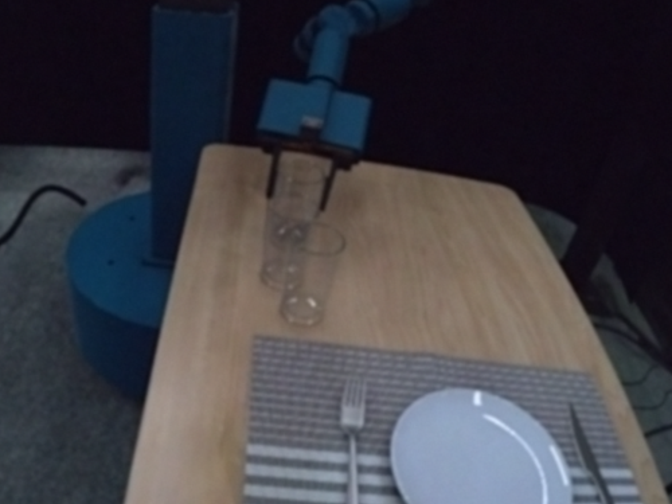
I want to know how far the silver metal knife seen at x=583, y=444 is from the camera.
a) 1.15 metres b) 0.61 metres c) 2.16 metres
b
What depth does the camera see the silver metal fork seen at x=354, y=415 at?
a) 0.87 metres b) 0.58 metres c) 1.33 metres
b
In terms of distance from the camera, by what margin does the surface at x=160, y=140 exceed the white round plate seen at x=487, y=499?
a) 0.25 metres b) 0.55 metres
b
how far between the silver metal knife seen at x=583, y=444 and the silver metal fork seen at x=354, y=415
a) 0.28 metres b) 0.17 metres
a
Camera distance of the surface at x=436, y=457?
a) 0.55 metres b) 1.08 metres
a
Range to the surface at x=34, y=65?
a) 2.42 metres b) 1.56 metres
b
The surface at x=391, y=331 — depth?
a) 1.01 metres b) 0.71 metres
b
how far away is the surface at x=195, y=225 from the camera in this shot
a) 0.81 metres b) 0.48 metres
a
